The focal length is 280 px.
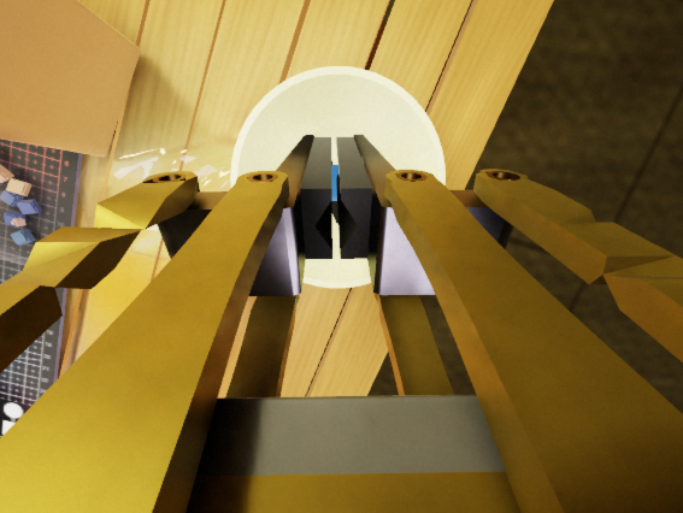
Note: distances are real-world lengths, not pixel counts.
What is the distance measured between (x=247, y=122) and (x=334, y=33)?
0.096m

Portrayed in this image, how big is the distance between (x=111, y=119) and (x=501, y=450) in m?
0.226

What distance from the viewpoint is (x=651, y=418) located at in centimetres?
1.7

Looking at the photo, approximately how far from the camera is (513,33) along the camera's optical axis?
0.169 m

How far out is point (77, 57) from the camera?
0.422 feet

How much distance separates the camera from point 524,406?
1.7 cm

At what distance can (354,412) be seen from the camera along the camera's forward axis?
0.021 meters

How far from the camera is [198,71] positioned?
0.548 ft

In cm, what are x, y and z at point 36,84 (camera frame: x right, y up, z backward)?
(-13.4, 7.5, -11.8)

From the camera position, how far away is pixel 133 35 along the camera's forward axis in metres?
0.162

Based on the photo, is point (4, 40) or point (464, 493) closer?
point (464, 493)

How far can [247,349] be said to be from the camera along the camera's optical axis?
5.3cm

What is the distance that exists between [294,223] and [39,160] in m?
0.219

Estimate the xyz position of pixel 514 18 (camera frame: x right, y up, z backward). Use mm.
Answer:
(102, 141, -167)

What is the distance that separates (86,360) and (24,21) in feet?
0.552

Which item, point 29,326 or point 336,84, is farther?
point 336,84

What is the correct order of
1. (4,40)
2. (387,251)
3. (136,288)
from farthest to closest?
(136,288), (4,40), (387,251)

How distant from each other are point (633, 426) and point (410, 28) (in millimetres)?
210

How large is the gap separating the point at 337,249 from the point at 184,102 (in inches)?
5.18

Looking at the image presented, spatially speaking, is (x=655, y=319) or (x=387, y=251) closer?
(x=655, y=319)

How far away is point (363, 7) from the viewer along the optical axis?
16.3 cm

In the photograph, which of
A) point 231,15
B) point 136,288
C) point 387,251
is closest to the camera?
point 387,251

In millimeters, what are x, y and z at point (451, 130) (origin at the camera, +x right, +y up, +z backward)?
(69, 80, -179)
